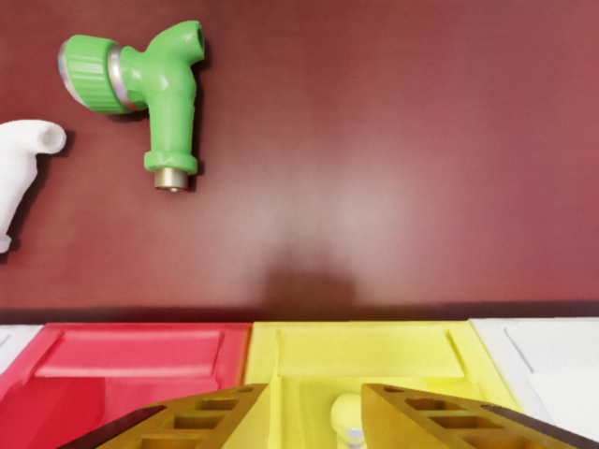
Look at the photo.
How far ahead of your fingertips is the green faucet at column 169, row 76, counting only the way the gripper faces? Answer in a sentence.
I'd say 6.6 centimetres.
I need to center on the green faucet at column 169, row 76. Shift left or right? Tell me briefly.
Left, I think.
The spot at pixel column 171, row 314 within 8 centimetres of the fingers' ends?
no
How far should I advance the hand so its fingertips are level with the spot at pixel column 442, row 277? Tell me briefly.
About 8.8 centimetres, forward only.
you're the gripper. is the spot at pixel column 44, row 357 less than 8 centimetres from your fingertips?
no
Compute the up-down displacement of the green faucet at column 169, row 76 from the gripper's pointing axis in the gripper's frame. Answer in a sentence.
Nudge it 14.8 centimetres up.
How should I move, left or right, to get my gripper in line with the spot at pixel column 442, row 277? Answer in a sentence.
The answer is right.
